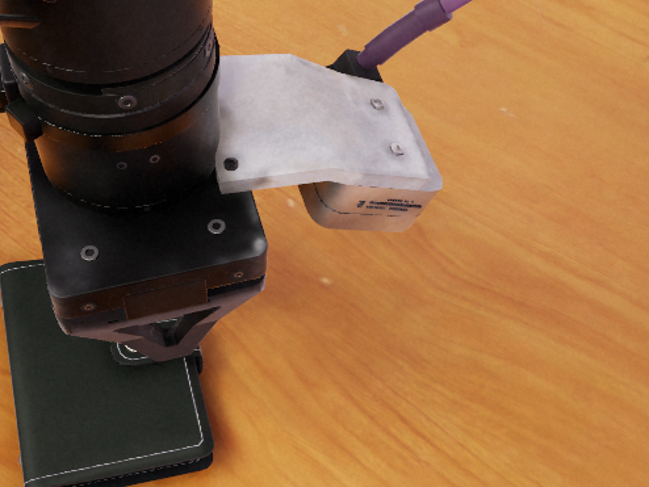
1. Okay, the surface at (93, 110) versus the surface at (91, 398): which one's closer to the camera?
the surface at (93, 110)
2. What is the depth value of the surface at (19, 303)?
0.421 m
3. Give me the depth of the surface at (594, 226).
0.505 m
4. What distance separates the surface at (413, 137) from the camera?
0.332 m
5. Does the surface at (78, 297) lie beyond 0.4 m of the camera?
no
